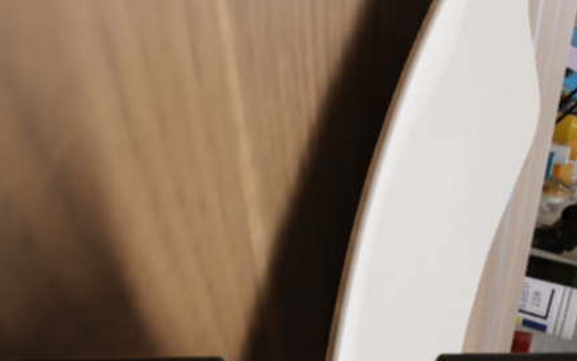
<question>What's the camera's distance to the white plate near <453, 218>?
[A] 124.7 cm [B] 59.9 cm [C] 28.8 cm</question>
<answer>C</answer>
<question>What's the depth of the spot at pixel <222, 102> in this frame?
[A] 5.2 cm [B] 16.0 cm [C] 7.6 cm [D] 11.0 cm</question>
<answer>D</answer>
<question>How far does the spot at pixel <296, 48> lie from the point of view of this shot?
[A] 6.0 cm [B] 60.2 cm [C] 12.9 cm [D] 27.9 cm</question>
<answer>C</answer>
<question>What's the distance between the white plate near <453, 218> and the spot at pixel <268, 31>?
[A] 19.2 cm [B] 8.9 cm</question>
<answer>A</answer>
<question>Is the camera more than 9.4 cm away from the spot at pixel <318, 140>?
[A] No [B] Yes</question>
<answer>B</answer>
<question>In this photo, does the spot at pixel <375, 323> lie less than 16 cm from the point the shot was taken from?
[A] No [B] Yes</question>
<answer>A</answer>
